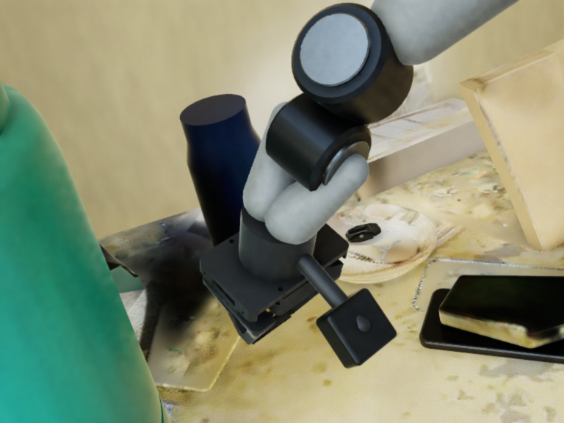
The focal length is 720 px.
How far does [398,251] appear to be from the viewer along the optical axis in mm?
782

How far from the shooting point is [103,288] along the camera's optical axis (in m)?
0.44

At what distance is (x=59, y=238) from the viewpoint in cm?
39.0

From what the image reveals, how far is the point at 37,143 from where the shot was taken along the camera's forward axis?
392 mm

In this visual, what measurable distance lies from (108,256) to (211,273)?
34.5cm

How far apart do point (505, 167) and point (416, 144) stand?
0.626ft

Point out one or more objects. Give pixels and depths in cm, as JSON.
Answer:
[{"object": "rectangular block", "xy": [523, 302], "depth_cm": 64.0}, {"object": "black phone", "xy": [452, 341], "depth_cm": 64.9}]

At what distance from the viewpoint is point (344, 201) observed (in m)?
0.48

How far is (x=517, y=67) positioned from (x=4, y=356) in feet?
1.76

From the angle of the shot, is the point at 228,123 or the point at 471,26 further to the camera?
the point at 228,123

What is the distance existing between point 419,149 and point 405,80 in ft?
1.44

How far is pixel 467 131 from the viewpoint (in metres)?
0.91

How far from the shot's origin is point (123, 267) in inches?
32.21

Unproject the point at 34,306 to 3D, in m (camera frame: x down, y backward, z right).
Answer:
(0.048, -0.369, -0.126)

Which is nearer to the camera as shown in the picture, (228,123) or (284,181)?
(284,181)

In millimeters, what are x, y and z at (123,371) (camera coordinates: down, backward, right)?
(98, -446, -98)

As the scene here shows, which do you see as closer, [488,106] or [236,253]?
[236,253]

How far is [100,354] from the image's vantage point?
1.378 ft
